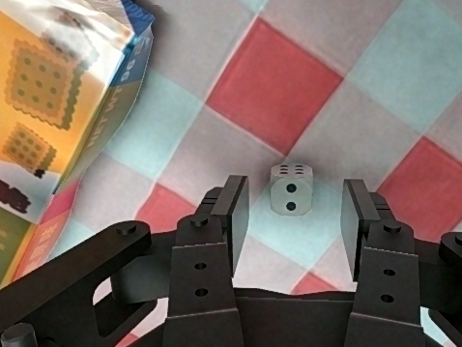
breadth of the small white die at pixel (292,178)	1.7 centimeters
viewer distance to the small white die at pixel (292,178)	16.0 centimeters
